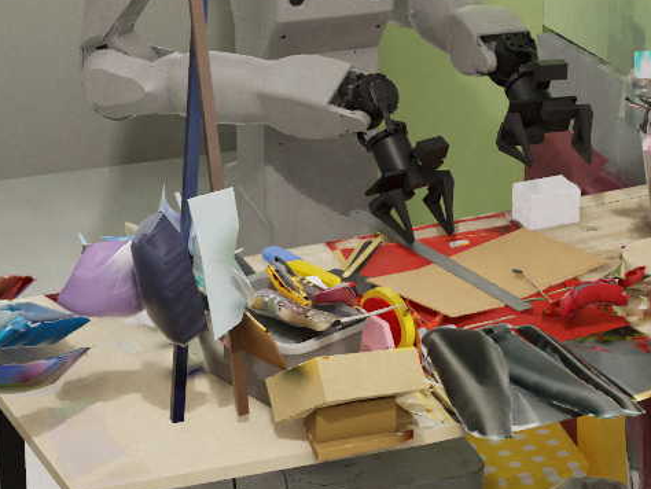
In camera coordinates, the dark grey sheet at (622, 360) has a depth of 391 cm.
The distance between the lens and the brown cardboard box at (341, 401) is 365 cm.
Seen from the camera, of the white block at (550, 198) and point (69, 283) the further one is the white block at (550, 198).
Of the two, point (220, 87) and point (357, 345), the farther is point (220, 87).
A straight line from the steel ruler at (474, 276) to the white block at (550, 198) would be 23 cm long.
